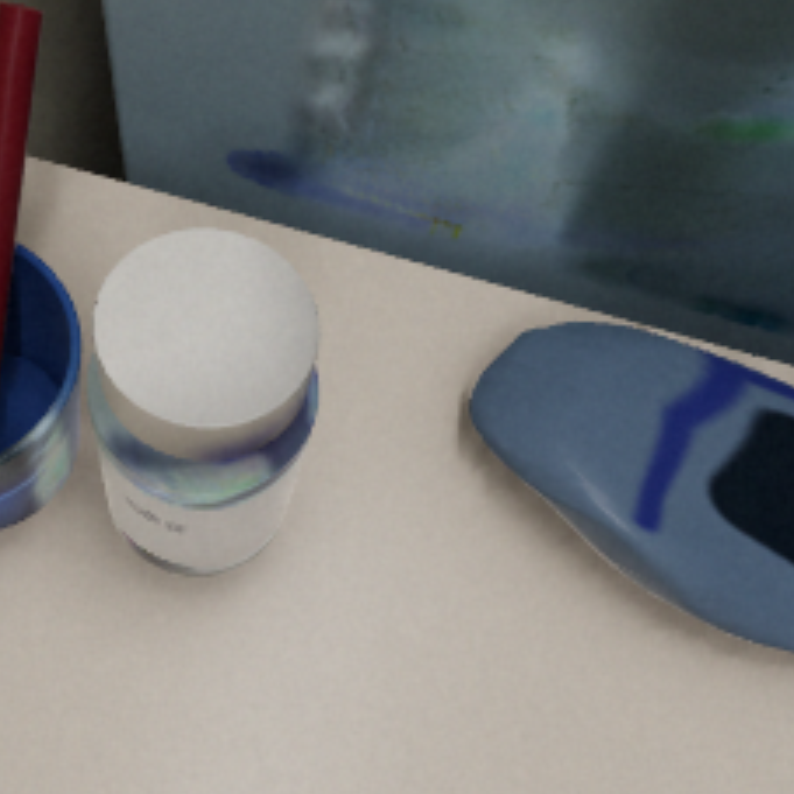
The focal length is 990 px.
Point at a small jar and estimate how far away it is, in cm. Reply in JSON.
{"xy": [148, 508], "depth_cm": 20.3}
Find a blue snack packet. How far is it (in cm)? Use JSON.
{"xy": [715, 480], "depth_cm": 24.1}
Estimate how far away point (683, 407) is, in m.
0.247
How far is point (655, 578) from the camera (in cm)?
23.7
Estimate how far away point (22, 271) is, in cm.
22.3
